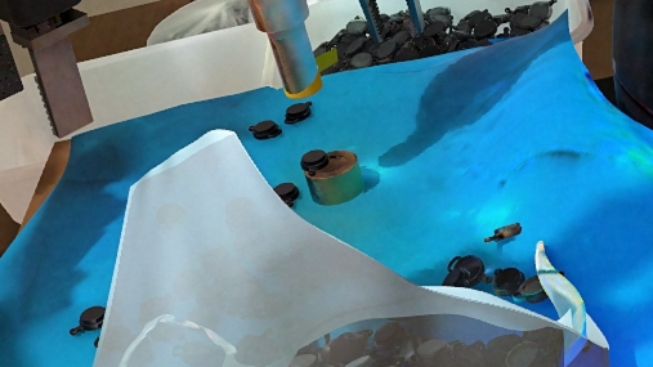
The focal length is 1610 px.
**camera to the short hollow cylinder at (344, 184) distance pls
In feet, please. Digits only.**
4

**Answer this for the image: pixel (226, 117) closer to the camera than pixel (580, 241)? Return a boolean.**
false

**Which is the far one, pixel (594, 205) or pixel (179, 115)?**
pixel (179, 115)

